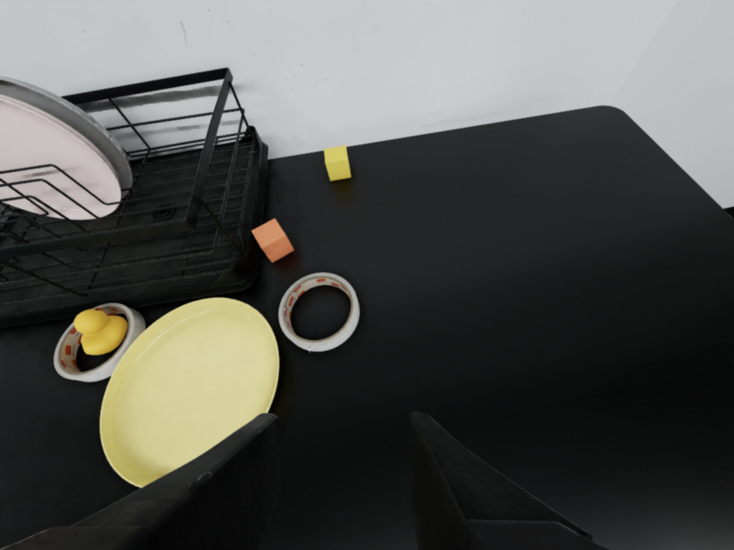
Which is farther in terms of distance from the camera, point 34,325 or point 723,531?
point 34,325

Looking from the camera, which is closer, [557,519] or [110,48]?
[557,519]

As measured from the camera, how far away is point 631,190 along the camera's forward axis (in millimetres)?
377

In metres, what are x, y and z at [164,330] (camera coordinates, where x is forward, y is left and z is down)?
(0.332, 0.242, 0.066)

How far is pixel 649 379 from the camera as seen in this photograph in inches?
10.50

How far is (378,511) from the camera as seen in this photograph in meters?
0.238

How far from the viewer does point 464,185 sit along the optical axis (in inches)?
16.20

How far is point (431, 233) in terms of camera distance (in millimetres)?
375

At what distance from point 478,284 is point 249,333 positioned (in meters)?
0.275

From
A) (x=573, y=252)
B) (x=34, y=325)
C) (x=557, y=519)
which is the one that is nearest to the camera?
(x=557, y=519)

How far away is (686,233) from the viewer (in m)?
0.338

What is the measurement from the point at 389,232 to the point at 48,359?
0.449 meters

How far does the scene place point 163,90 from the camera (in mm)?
438

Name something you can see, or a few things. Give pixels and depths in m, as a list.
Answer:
- orange cube (270, 230): 0.358 m
- white tape roll (344, 335): 0.299 m
- black dish rack (200, 76): 0.401 m
- yellow rubber duck (107, 334): 0.322 m
- yellow cube (339, 164): 0.418 m

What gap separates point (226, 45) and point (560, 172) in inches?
20.47

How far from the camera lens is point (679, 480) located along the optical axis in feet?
0.752

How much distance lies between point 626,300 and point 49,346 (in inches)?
26.85

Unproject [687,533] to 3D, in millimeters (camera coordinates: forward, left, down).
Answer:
(214, -246, 199)
